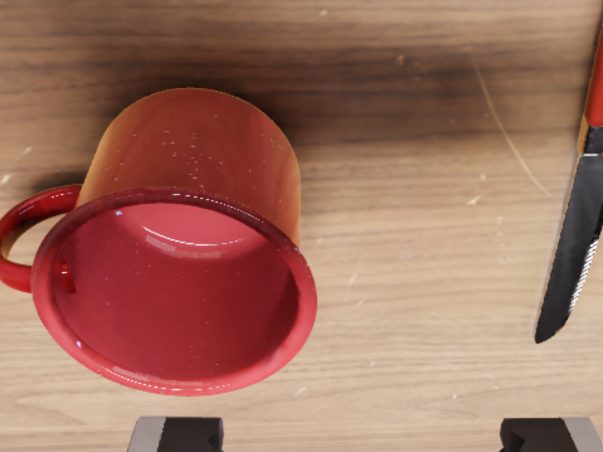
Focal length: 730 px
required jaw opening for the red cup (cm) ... 10.7
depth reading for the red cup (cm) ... 31.1
